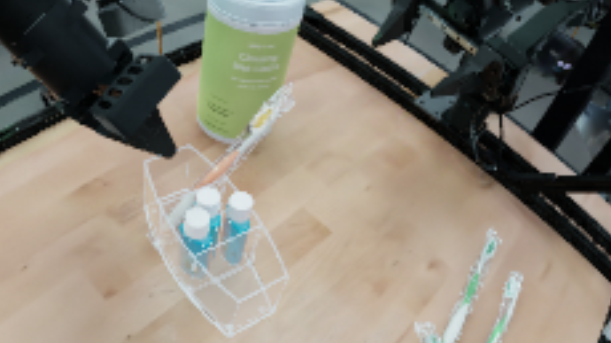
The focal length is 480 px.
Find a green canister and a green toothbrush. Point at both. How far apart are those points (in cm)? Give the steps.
Green canister: at (259, 19), depth ≈ 46.4 cm
Green toothbrush: at (452, 328), depth ≈ 48.4 cm
Gap in the image plane ≈ 39.1 cm
Depth gap = 48.4 - 46.4 = 2.0 cm
Total distance = √(gap in the image plane² + depth gap²) = √(39.1² + 2.0²) = 39.2 cm
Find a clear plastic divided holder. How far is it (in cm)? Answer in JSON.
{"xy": [237, 264], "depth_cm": 47.8}
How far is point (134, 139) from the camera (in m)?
0.34
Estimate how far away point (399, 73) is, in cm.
75.8
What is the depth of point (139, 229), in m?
0.51
